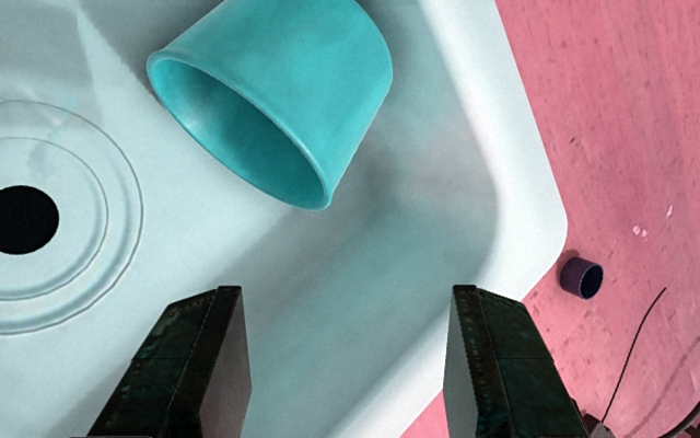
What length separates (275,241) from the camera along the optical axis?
0.710ft

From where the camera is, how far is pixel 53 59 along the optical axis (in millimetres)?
163

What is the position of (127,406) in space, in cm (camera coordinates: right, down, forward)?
(-3.2, 2.7, 8.6)

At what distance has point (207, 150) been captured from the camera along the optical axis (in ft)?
0.627

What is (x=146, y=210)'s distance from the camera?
0.188 meters

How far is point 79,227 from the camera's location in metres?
0.180

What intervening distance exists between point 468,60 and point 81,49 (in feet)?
0.351

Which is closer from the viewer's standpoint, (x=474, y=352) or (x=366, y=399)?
(x=474, y=352)

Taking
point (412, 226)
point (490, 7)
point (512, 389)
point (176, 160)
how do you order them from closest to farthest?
point (512, 389)
point (490, 7)
point (176, 160)
point (412, 226)

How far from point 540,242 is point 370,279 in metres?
0.059

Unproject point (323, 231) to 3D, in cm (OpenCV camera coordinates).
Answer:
(-1.0, 0.5, 22.7)

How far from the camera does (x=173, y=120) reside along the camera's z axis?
18.5cm

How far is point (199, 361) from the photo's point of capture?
0.309 ft

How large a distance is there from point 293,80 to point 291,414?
102 mm

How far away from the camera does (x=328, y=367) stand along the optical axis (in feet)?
0.625

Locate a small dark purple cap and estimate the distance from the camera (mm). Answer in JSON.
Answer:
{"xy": [588, 273], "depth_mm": 354}

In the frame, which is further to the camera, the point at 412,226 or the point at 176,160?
the point at 412,226

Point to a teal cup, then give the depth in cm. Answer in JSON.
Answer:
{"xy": [270, 84], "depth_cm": 14.0}

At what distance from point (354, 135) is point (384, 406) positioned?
8.3 centimetres
